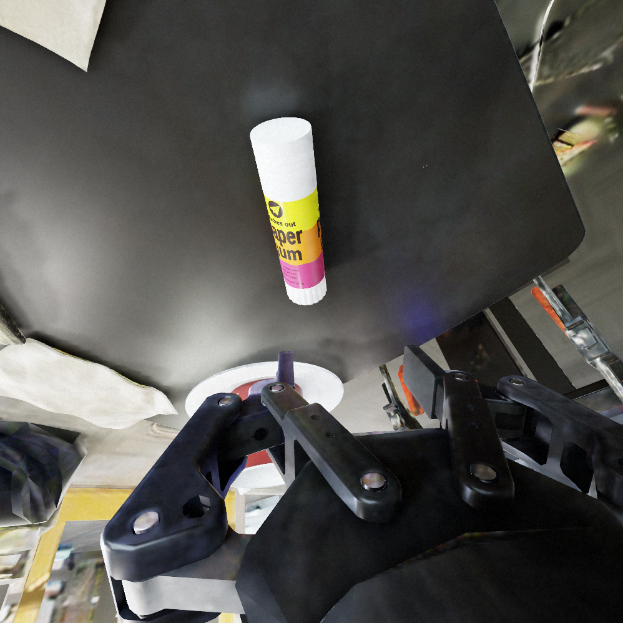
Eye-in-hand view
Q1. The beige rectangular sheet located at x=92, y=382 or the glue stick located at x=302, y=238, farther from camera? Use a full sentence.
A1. Seen from the camera, of the beige rectangular sheet located at x=92, y=382 and the glue stick located at x=302, y=238 the further one is the beige rectangular sheet.

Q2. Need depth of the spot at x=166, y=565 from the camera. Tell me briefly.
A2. The depth of the spot at x=166, y=565 is 2.5 in.

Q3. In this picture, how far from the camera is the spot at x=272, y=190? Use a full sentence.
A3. The distance between the lens and the spot at x=272, y=190 is 6.4 in.

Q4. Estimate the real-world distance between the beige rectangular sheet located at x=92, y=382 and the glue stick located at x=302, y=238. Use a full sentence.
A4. The distance from the beige rectangular sheet located at x=92, y=382 to the glue stick located at x=302, y=238 is 10.7 in.

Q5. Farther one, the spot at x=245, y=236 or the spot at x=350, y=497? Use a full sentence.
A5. Between the spot at x=245, y=236 and the spot at x=350, y=497, the object deeper in the scene is the spot at x=245, y=236.

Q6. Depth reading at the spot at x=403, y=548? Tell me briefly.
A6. The depth of the spot at x=403, y=548 is 2.4 in.

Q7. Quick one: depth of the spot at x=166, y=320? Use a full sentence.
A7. Measured from the camera, the spot at x=166, y=320 is 10.5 in away.

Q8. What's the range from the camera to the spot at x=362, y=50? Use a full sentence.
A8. Looking through the camera, the spot at x=362, y=50 is about 5.7 in away.

